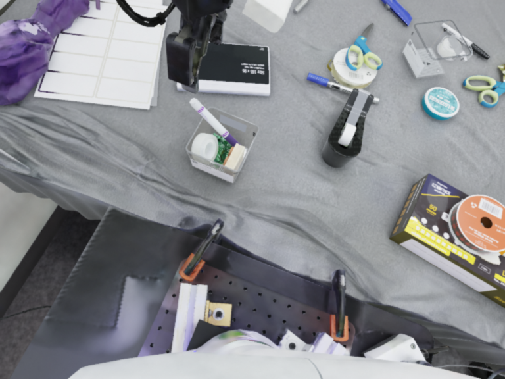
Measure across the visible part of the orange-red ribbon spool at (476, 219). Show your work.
Real size ≈ 10.1 cm
Opposite edges: (476, 194), (476, 254)
Apparent size = 254 - 194 = 60 px
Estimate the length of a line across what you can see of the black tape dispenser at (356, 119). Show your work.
Real size ≈ 16.3 cm
Opposite edges: (333, 167), (370, 92)
Apparent size = √((370 - 333)² + (167 - 92)²) = 84 px
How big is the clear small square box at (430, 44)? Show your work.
Real size ≈ 13.1 cm
Opposite edges: (417, 23), (448, 72)
Apparent size = √((448 - 417)² + (72 - 23)²) = 58 px
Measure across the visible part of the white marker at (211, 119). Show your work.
Real size ≈ 9.3 cm
Opposite edges: (191, 99), (227, 135)
Apparent size = √((227 - 191)² + (135 - 99)²) = 51 px
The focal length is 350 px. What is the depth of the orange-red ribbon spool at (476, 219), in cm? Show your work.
Distance from the camera = focal length · real size / apparent size = 350 · 10.1 / 60 = 58.9 cm
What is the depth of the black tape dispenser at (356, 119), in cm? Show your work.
Distance from the camera = focal length · real size / apparent size = 350 · 16.3 / 84 = 67.9 cm
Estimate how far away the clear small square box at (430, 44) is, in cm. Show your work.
Distance from the camera = focal length · real size / apparent size = 350 · 13.1 / 58 = 79.1 cm
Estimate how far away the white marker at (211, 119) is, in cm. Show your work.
Distance from the camera = focal length · real size / apparent size = 350 · 9.3 / 51 = 63.8 cm
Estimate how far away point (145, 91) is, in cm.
70.5
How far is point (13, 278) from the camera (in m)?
1.141
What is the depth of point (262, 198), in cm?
65.2
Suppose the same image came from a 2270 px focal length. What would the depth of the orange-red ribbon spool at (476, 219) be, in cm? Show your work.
Distance from the camera = focal length · real size / apparent size = 2270 · 10.1 / 60 = 382.1 cm
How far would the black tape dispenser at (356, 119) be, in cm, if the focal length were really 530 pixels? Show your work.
Distance from the camera = focal length · real size / apparent size = 530 · 16.3 / 84 = 102.8 cm
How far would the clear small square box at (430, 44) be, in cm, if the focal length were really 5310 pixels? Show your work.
Distance from the camera = focal length · real size / apparent size = 5310 · 13.1 / 58 = 1199.3 cm
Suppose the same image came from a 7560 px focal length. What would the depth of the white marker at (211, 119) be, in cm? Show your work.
Distance from the camera = focal length · real size / apparent size = 7560 · 9.3 / 51 = 1378.6 cm
